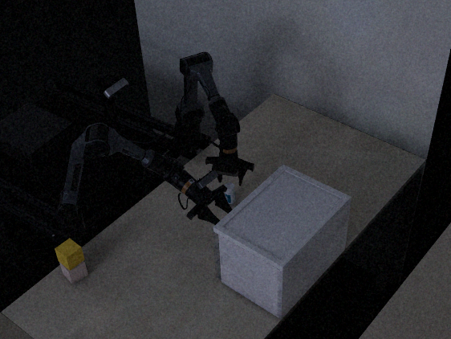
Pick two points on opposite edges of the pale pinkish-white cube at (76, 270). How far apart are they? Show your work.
True size ~ 7.7 cm
Edges: (63, 274), (86, 267)
Apparent size = sqrt((86 - 63)**2 + (274 - 267)**2) = 24 px
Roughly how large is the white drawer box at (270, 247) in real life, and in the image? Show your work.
True size ~ 42.5 cm
Edges: (233, 289), (327, 185)
Apparent size = sqrt((327 - 233)**2 + (289 - 185)**2) = 140 px
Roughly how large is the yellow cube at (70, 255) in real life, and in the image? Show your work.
True size ~ 8.3 cm
Edges: (61, 243), (77, 264)
Apparent size = sqrt((77 - 61)**2 + (264 - 243)**2) = 26 px
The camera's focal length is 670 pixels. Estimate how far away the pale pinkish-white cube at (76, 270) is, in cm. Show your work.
Distance = focal length * true size / apparent size = 670 * 7.7 / 24 = 215.0 cm
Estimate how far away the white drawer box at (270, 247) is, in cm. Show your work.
Distance = focal length * true size / apparent size = 670 * 42.5 / 140 = 203.4 cm
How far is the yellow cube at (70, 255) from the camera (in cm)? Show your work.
Distance = focal length * true size / apparent size = 670 * 8.3 / 26 = 213.9 cm
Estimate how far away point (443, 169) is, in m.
3.501
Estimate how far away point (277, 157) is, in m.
2.518
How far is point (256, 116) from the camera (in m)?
2.710
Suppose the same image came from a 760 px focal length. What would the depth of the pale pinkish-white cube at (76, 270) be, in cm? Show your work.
Distance = focal length * true size / apparent size = 760 * 7.7 / 24 = 243.8 cm
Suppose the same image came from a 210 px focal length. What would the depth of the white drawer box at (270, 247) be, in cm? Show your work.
Distance = focal length * true size / apparent size = 210 * 42.5 / 140 = 63.8 cm
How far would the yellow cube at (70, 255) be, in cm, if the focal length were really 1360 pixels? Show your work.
Distance = focal length * true size / apparent size = 1360 * 8.3 / 26 = 434.2 cm
